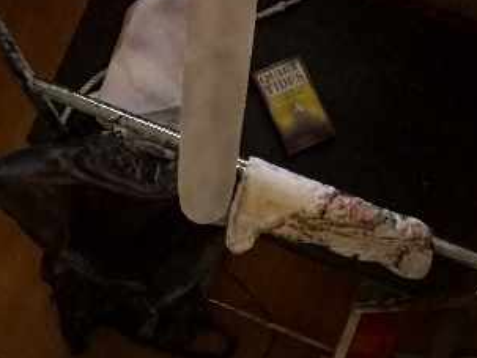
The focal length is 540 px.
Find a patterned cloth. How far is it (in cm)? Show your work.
Pixel: (345, 231)
Endpoints: (233, 200), (424, 274)
Span in pixels = sqrt((424 - 233)**2 + (274 - 200)**2) = 205 px
True span ~ 26.3 cm
Depth = focal length * true span / span in pixels = 540 * 26.3 / 205 = 69.3 cm
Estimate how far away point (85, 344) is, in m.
1.486
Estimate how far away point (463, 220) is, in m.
1.053
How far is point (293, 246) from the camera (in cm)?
105.8
